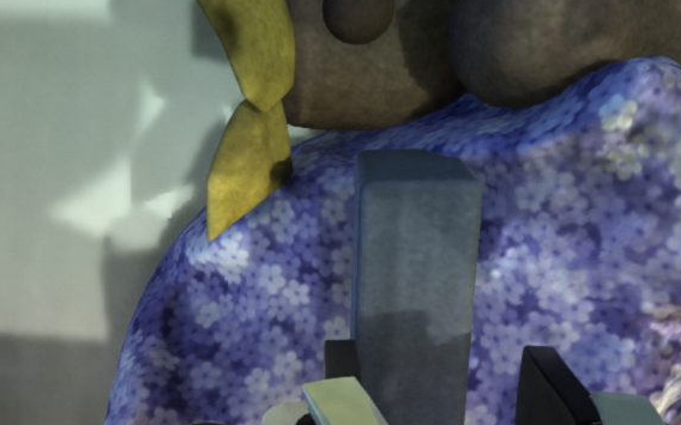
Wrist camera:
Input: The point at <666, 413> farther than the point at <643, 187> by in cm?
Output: ~3.0cm
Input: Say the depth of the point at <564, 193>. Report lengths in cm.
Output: ~18.6cm
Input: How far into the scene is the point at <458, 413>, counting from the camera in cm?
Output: ~18.4cm
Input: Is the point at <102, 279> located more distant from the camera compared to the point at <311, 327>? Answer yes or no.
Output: yes
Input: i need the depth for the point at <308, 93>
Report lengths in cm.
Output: ~22.8cm
